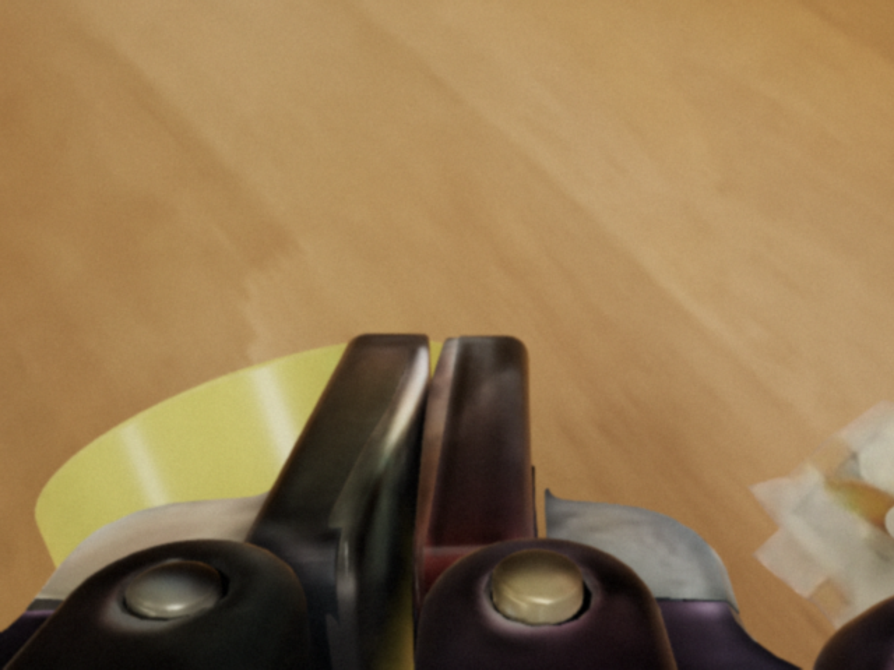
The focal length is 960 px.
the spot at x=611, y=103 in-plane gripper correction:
Right: 2.7cm and up: 1.1cm
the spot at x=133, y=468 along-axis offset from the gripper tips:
3.6cm
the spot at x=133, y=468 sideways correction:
Left: 4.8cm
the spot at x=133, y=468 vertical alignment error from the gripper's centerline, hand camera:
Down: 2.4cm
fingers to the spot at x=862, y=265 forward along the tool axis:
11.5cm
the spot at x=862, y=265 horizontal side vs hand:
Right
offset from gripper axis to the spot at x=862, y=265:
Right: 7.9cm and down: 1.8cm
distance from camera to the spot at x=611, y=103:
23.6cm
